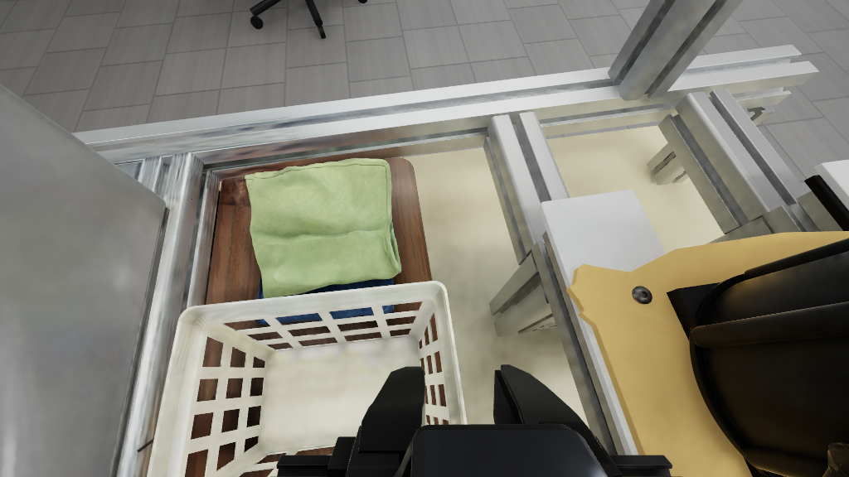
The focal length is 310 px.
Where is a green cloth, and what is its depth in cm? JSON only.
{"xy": [294, 219], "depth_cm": 23.6}
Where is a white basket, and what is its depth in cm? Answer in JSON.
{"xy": [342, 378], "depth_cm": 21.0}
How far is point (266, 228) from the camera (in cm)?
23.7
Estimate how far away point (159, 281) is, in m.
0.202
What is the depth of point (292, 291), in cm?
22.2
